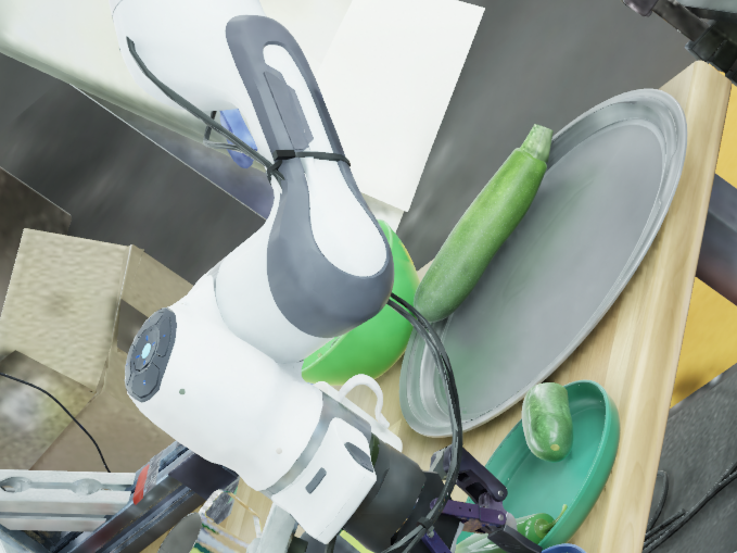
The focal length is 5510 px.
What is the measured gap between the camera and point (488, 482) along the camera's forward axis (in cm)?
412.9

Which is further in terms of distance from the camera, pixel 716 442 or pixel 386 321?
pixel 716 442

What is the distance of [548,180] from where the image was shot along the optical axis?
4.615m

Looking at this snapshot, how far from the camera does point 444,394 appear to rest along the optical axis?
4.538 meters

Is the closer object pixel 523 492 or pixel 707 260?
pixel 523 492

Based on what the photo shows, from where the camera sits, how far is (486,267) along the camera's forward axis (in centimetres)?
460.8

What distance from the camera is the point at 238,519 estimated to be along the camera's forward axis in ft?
15.612

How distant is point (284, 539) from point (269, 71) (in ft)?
1.141

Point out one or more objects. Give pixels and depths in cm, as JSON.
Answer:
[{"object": "long green vegetable", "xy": [462, 251], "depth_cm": 459.0}, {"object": "cut cucumber", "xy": [550, 423], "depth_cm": 424.6}]

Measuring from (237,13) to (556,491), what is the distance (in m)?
0.455

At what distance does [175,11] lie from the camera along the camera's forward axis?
4121 millimetres

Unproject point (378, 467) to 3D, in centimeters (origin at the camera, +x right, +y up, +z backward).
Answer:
(0.7, -14.0, -404.7)

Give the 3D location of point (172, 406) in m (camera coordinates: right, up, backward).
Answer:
(-0.142, -0.094, -3.990)

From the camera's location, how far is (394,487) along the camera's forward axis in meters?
4.052

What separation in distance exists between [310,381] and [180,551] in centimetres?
18.1

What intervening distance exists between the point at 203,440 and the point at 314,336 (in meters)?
0.112

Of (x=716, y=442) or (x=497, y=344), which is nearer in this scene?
(x=497, y=344)

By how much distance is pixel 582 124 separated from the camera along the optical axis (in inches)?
181.14
